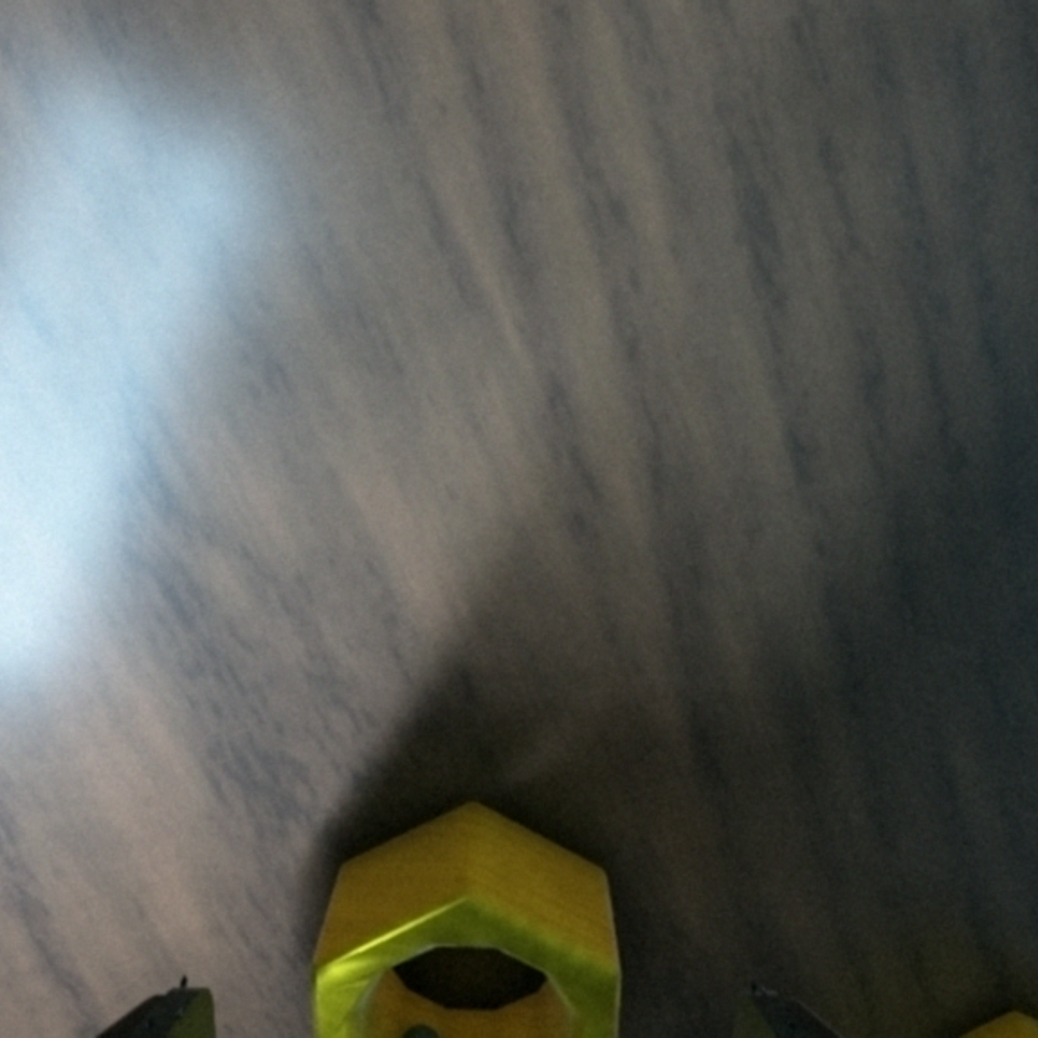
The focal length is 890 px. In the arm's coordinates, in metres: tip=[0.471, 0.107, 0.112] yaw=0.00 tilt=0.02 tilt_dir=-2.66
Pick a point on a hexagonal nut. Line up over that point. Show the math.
Hexagonal nut: pixel (552, 891)
Going straight down, the gripper lands at: (481, 914)
Error right in the image: about 0.008 m
Error up in the image: about 0.011 m
Image right, in the arm's axes = (cos(yaw), sin(yaw)) = (cos(0.00), sin(0.00)) = (1.000, 0.000)
Image up, in the arm's axes = (-sin(yaw), cos(yaw)) = (0.000, 1.000)
Move = error right * image right + error up * image up = 0.008 * (1.000, 0.000) + 0.011 * (0.000, 1.000) = (0.008, 0.011) m
Target = tip + move = (0.471, 0.107) + (0.008, 0.011) = (0.479, 0.118) m
Distance to move = sqrt(0.008^2 + 0.011^2) = 0.014 m
Lined up to begin with (within 0.02 m)? 0.014 < 0.02, so yes
